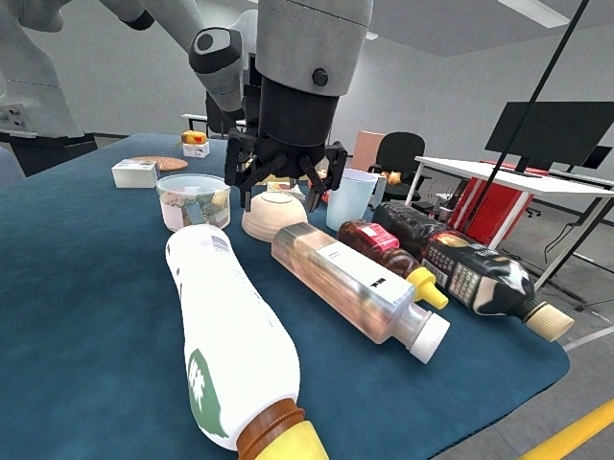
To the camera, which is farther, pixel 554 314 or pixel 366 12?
pixel 554 314

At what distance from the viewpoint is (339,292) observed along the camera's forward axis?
0.205 meters

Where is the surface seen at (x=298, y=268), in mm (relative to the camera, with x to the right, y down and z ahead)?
(-9, 44, 243)

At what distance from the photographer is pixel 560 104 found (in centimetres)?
125.9

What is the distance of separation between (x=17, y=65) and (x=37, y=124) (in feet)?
0.468

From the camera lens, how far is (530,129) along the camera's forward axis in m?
1.389

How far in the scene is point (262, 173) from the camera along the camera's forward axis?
9.65 inches

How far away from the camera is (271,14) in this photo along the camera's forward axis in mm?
148

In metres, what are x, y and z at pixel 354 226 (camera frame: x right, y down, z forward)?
(0.071, -0.005, 0.317)

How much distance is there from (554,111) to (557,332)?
6.062 ft

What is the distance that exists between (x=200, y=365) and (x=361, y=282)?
13.9 cm

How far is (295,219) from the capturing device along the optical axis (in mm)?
340

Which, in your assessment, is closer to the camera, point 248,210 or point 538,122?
point 248,210

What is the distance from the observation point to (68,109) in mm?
689

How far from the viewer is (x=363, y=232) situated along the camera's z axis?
0.303m

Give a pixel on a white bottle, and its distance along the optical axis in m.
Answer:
(240, 402), 0.104 m

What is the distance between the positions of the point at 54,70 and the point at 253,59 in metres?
0.872

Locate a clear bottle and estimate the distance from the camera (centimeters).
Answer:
(327, 264), 22.2 centimeters

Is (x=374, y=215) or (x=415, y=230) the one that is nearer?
(x=415, y=230)
